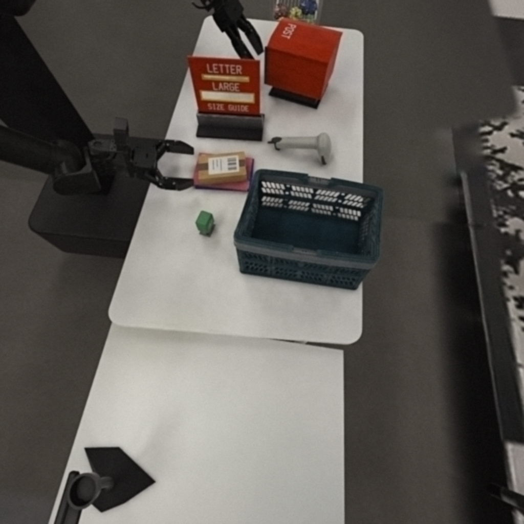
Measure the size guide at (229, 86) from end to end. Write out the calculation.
Physical size ~ 18.9 cm
Edge pixels: (192, 84), (259, 88)
Size in the image = sqrt((259 - 192)**2 + (88 - 84)**2) = 67 px
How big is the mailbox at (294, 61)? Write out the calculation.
Physical size ~ 22.5 cm
Edge pixels: (264, 54), (333, 71)
Size in the image = sqrt((333 - 264)**2 + (71 - 54)**2) = 71 px
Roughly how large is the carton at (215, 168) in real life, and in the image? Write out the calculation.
Physical size ~ 13.5 cm
Edge pixels: (198, 170), (245, 165)
Size in the image = sqrt((245 - 198)**2 + (170 - 165)**2) = 47 px
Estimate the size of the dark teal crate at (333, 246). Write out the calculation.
Physical size ~ 30.1 cm
Edge pixels: (239, 218), (380, 239)
Size in the image = sqrt((380 - 239)**2 + (239 - 218)**2) = 143 px
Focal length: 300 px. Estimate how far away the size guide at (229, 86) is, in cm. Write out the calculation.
Distance from the camera = focal length * physical size / size in the image = 300 * 18.9 / 67 = 84.6 cm
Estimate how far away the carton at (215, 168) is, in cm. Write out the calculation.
Distance from the camera = focal length * physical size / size in the image = 300 * 13.5 / 47 = 86.2 cm
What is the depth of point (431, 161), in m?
1.90
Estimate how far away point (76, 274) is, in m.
1.60
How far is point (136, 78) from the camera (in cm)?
217.1
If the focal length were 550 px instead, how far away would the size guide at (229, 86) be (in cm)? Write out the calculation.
Distance from the camera = focal length * physical size / size in the image = 550 * 18.9 / 67 = 155.1 cm
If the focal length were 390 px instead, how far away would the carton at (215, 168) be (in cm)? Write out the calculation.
Distance from the camera = focal length * physical size / size in the image = 390 * 13.5 / 47 = 112.0 cm
